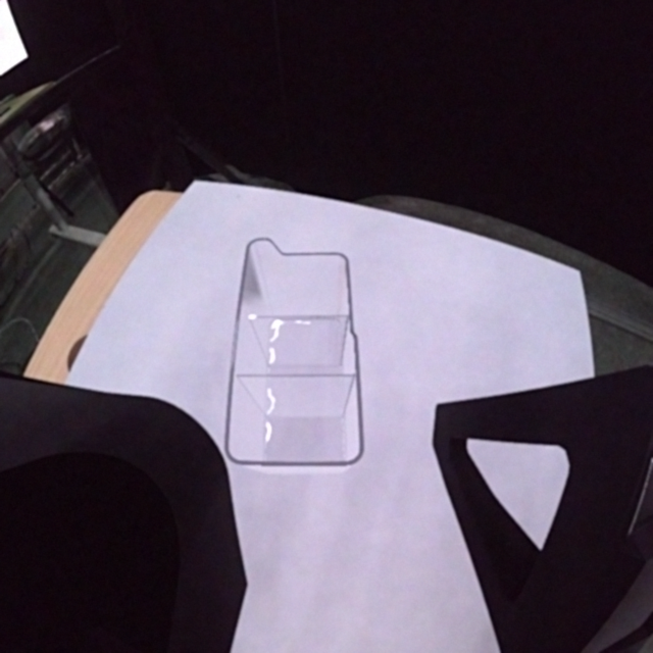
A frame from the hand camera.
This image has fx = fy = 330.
- the point at (183, 233) depth value: 33 cm
- the point at (454, 405) depth value: 8 cm
- the point at (261, 231) depth value: 33 cm
- the point at (430, 488) depth value: 22 cm
- the point at (363, 620) depth value: 17 cm
